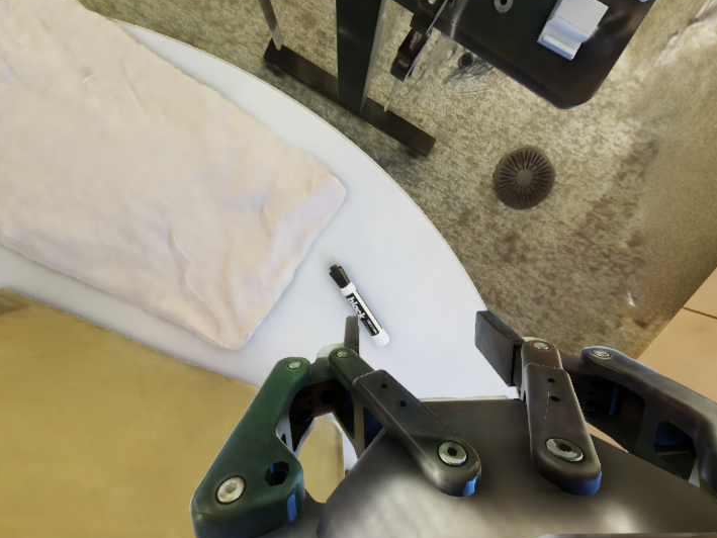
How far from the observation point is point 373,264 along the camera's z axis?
0.366m

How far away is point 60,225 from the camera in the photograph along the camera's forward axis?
0.327 meters

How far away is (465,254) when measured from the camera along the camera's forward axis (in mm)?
1107

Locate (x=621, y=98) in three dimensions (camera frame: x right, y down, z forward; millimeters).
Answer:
(916, -597, 1007)

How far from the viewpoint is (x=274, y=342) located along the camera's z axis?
0.384 m

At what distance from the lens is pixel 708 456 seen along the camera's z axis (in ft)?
0.230

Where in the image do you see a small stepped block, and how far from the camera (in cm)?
(559, 34), 29.4 cm

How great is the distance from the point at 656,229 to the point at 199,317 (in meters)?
1.551

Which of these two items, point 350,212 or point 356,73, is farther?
point 356,73

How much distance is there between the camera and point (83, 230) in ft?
1.088

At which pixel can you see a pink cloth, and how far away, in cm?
(183, 164), 31.9 cm

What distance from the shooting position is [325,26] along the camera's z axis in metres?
0.913

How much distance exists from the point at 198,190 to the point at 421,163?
857 millimetres

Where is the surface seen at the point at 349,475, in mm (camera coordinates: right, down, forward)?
(-2, 49, 70)

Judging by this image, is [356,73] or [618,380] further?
[356,73]

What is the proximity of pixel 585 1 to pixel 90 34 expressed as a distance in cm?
50.3

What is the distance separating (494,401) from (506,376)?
0.154 ft

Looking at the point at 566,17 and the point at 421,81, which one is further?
the point at 421,81

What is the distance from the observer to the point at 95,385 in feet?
0.962
